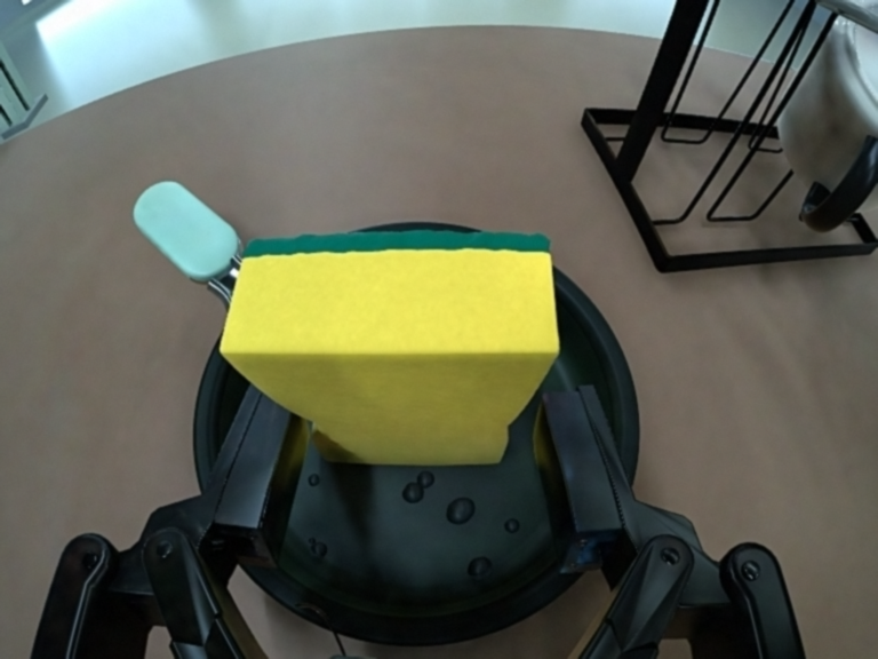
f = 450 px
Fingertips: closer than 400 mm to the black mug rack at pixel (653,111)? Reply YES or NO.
YES
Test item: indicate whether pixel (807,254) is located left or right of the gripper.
Right.
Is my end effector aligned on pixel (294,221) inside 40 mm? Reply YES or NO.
NO
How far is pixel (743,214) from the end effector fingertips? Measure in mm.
About 249 mm from pixel (743,214).
